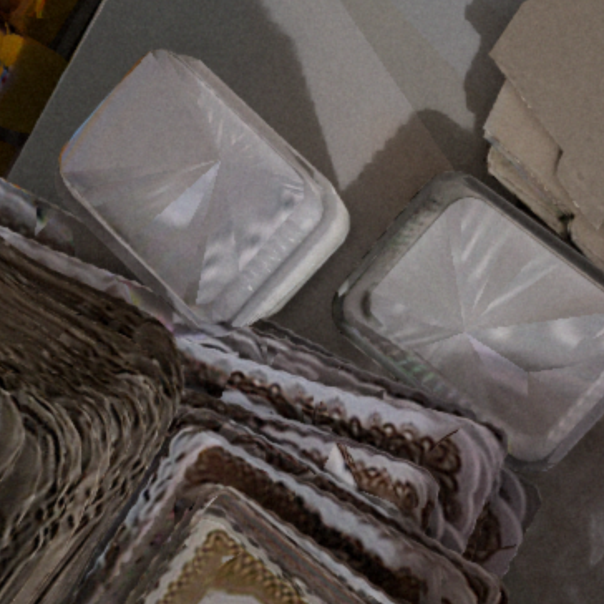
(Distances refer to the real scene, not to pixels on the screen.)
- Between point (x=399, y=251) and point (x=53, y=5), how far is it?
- Roughly 0.903 meters.
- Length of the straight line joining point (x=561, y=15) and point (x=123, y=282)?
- Roughly 0.332 meters.
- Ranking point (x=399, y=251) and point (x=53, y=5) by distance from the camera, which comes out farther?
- Point (x=53, y=5).
